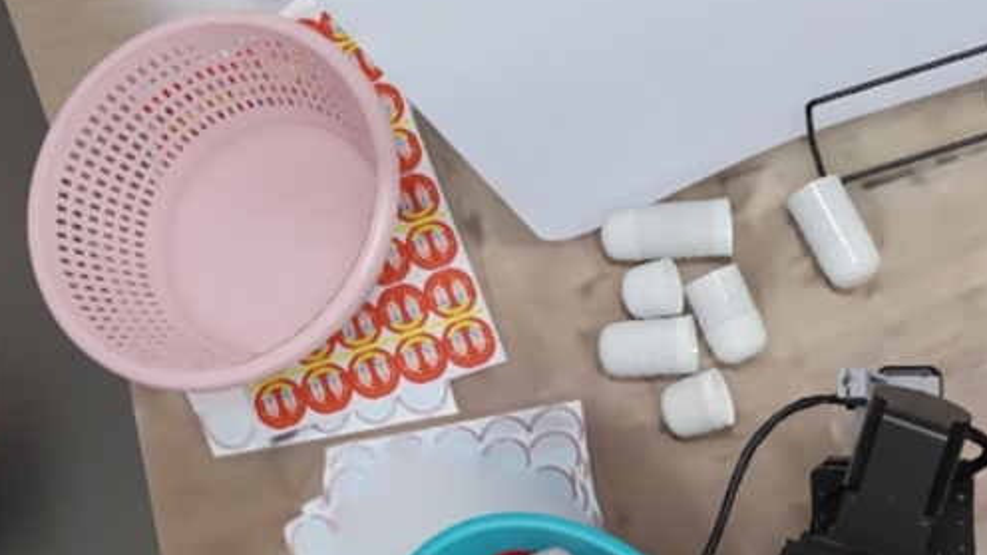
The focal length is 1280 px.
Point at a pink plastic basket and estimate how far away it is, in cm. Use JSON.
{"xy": [311, 227], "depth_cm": 109.8}
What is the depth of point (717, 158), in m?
1.016
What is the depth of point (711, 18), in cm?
79.7
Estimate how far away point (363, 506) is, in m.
1.047
